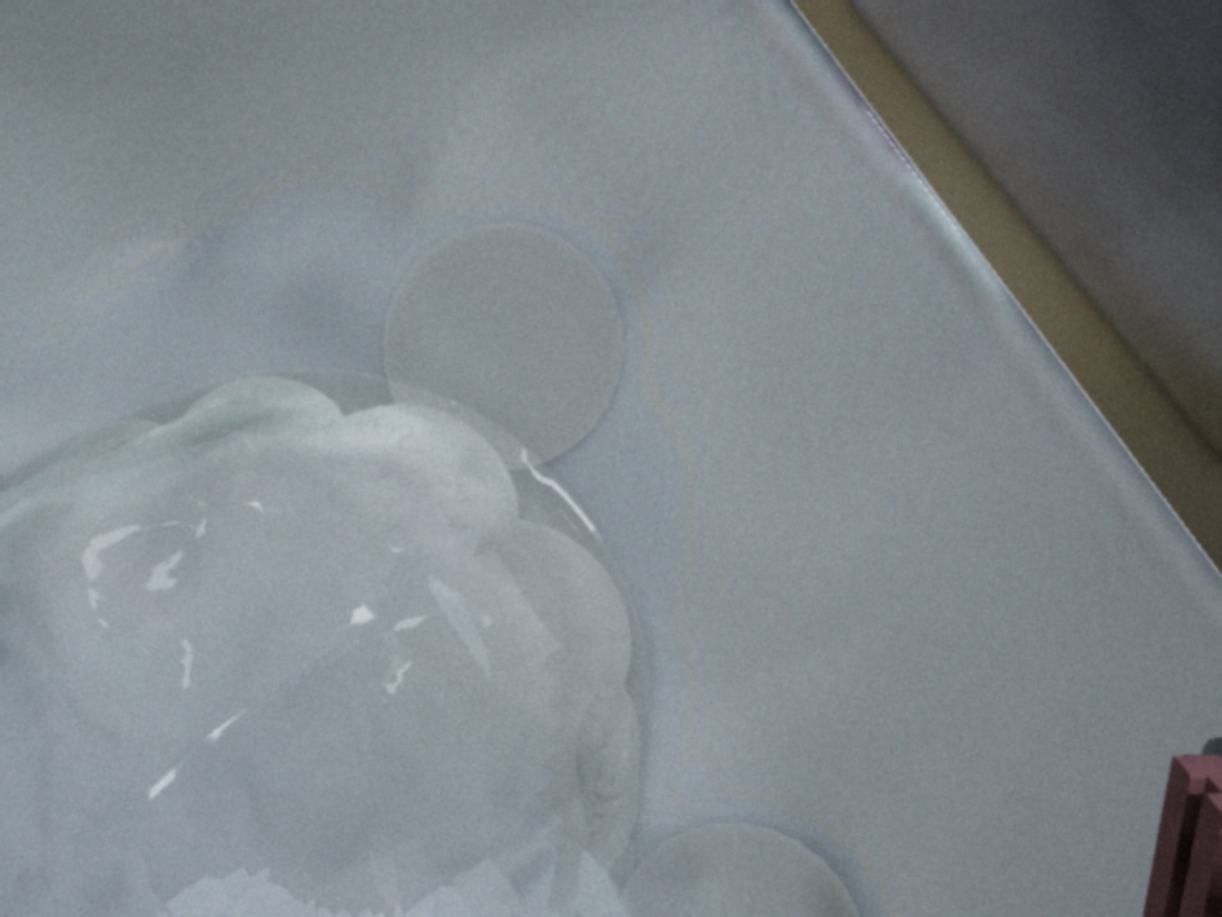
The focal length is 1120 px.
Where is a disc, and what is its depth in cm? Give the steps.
Location: (518, 285)
Edge pixels: (408, 273), (617, 383)
Size in pixels = √((617 - 408)² + (383 - 273)²) = 236 px
Actual size ≈ 5.1 cm
Depth = focal length · actual size / size in pixels = 1120 · 5.1 / 236 = 24.2 cm
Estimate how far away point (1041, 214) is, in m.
0.858
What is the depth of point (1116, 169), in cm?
63.2
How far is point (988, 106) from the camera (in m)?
0.777
